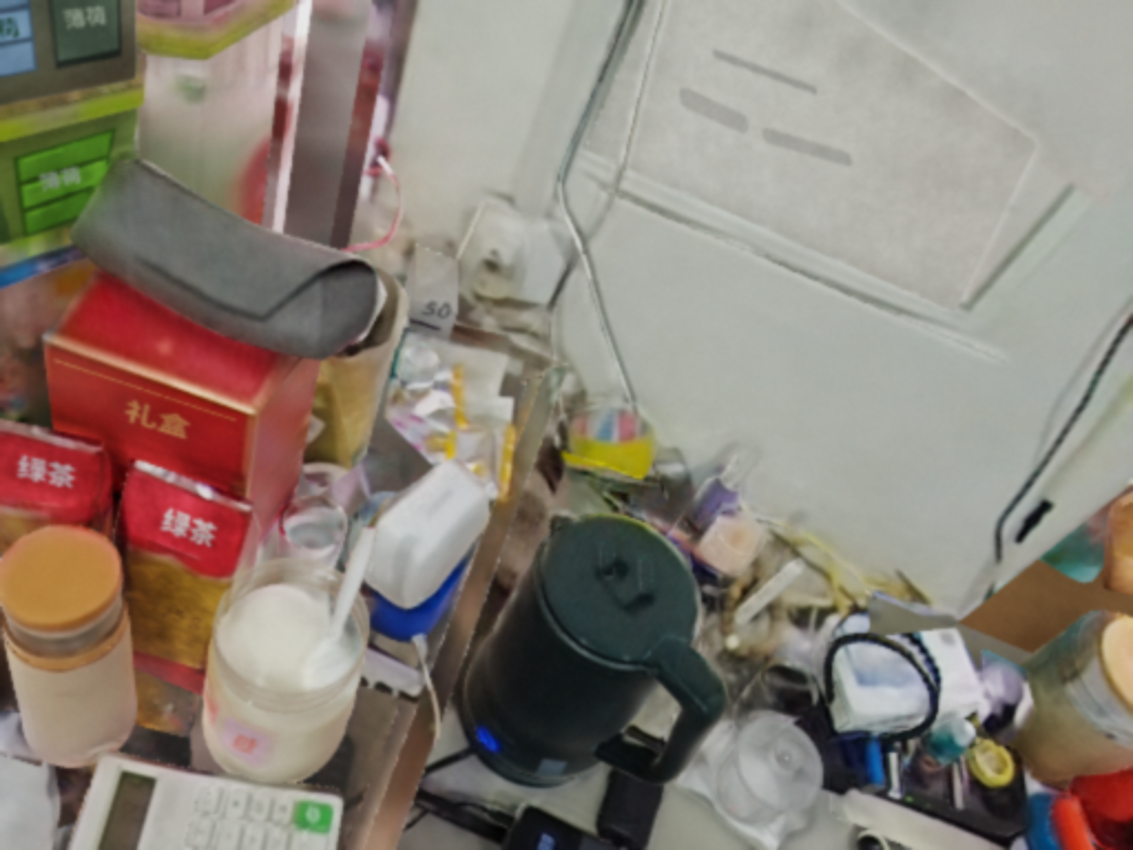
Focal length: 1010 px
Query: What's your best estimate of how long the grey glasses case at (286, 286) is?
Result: 184 mm
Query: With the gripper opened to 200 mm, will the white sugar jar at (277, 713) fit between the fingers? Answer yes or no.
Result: yes
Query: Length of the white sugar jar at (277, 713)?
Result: 157 mm
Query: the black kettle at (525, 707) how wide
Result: 199 mm
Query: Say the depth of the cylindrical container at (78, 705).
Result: 598 mm
